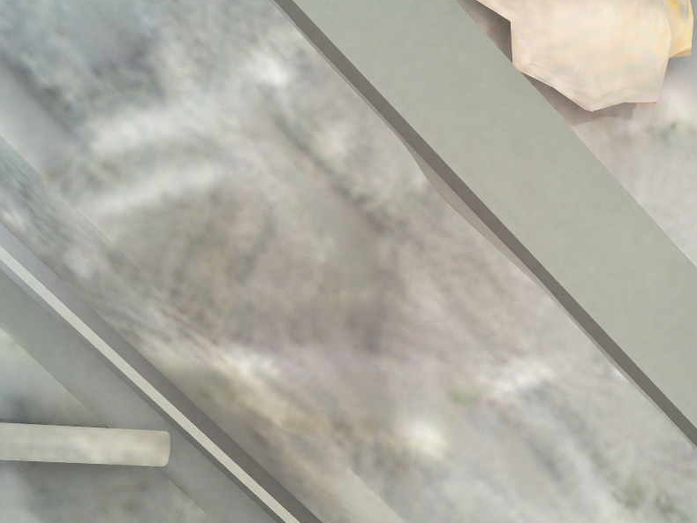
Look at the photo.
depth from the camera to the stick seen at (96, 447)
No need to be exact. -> About 0.12 metres.
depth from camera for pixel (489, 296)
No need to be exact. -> It's roughly 0.13 metres from the lens.
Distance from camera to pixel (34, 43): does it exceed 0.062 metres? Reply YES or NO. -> YES
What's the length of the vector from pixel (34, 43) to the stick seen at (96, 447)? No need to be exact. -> 0.05 metres
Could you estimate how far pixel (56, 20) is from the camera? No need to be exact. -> Approximately 0.12 metres.
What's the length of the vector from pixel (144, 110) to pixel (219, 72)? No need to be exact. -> approx 0.01 metres
